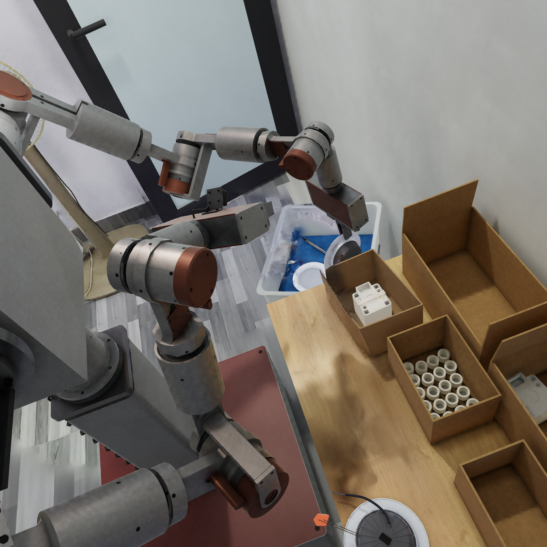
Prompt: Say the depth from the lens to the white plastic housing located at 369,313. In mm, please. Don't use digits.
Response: Eight hundred ninety millimetres.

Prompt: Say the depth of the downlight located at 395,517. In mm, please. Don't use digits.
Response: Six hundred ninety-nine millimetres.

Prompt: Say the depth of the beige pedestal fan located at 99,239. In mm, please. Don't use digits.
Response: Two thousand two hundred thirty-five millimetres.

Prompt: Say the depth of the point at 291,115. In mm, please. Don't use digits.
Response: Two thousand two hundred eighty millimetres.

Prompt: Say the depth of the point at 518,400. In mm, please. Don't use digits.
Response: Six hundred seventy-two millimetres.

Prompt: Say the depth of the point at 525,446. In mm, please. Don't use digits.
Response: Six hundred fifty-nine millimetres.

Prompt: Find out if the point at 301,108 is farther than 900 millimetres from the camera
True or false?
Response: True.

